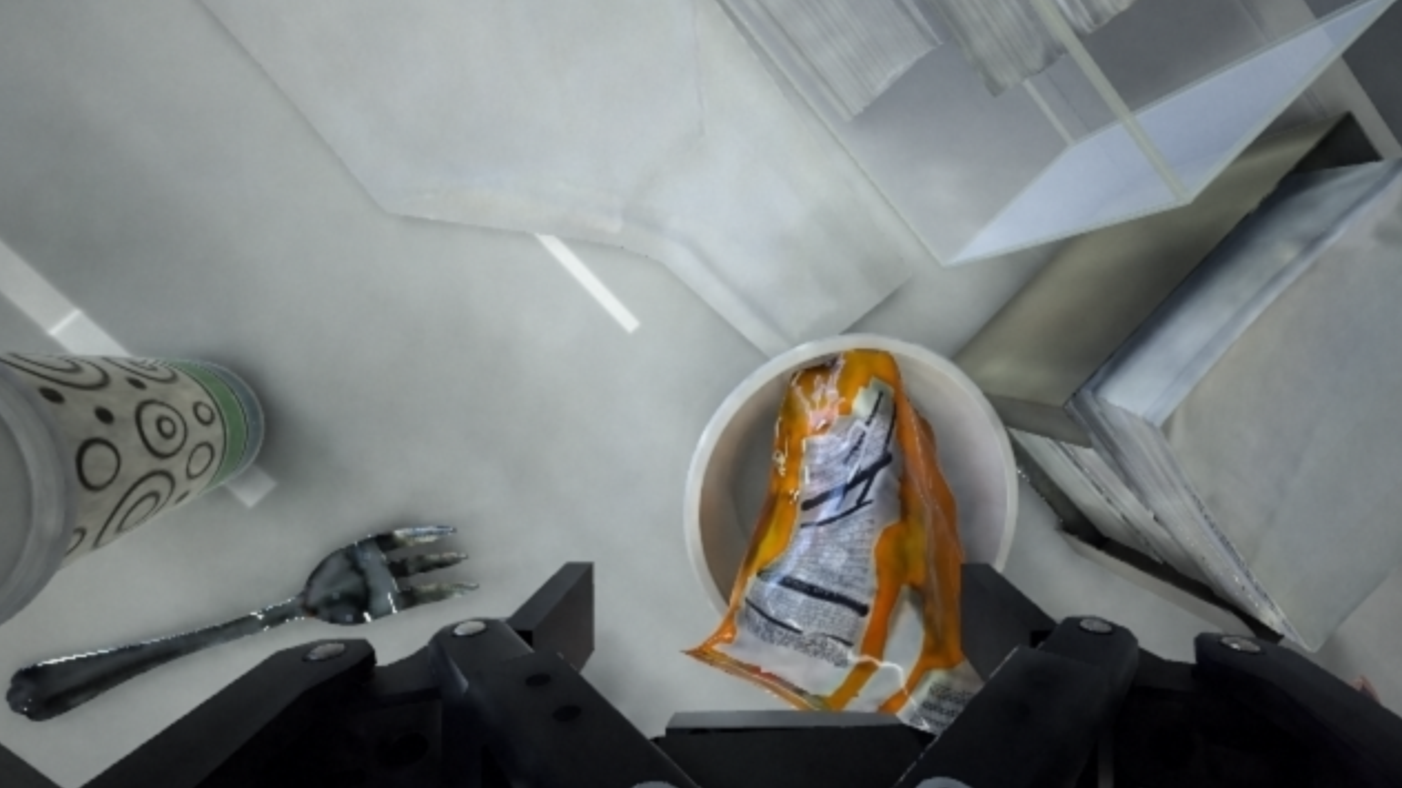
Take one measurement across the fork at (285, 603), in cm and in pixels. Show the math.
True span ≈ 20.0 cm
Opposite edges: (8, 687), (454, 553)
Span in the image = √((454 − 8)² + (687 − 553)²) = 466 px
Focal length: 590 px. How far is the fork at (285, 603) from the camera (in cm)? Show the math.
Distance = focal length × true span / span in the image = 590 × 20.0 / 466 = 25.3 cm
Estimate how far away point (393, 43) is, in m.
0.272
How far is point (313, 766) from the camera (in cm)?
8.3
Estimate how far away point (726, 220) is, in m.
0.299
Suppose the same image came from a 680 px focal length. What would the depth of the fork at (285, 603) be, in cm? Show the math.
Distance = focal length × true span / span in the image = 680 × 20.0 / 466 = 29.2 cm
